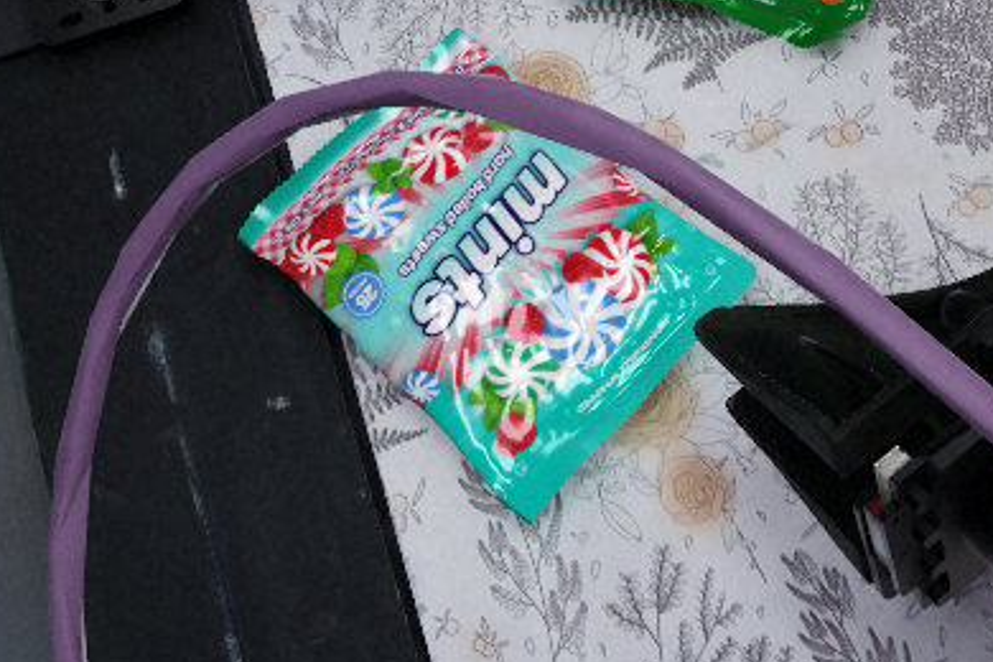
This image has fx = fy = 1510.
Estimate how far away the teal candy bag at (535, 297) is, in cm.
64.3
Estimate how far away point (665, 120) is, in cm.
65.4
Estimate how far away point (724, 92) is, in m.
0.66
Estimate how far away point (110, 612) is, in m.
0.58
